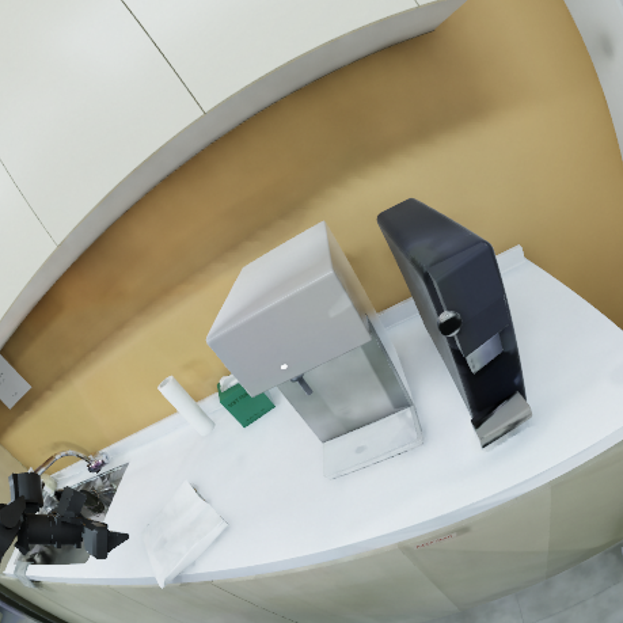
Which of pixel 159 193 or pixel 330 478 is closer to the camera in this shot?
pixel 330 478

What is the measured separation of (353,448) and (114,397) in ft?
3.14

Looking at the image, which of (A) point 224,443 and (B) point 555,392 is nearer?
(B) point 555,392

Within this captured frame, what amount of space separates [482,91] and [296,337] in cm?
79.4

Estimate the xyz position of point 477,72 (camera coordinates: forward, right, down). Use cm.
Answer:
(70.3, 41.7, -62.1)

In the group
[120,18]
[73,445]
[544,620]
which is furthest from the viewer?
[73,445]

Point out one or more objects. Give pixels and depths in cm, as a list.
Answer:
- white cloth [196, 520]: 72.2 cm
- white paper roll [170, 387]: 96.9 cm
- drip tray [371, 444]: 64.9 cm
- black coffee machine [422, 239]: 51.7 cm

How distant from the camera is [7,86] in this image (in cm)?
43.1

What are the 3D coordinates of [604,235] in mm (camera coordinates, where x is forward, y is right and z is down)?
(868, 946, -279)

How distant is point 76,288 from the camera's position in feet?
3.16

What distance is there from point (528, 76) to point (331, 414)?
1.01 m

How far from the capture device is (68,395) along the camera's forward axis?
1.16 meters

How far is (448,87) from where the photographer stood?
28.68 inches

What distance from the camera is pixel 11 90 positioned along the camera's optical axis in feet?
1.44

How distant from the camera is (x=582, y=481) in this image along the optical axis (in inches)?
18.72

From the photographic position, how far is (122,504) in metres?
0.95

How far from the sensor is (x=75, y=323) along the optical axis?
1.02 m

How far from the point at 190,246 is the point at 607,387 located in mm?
1008
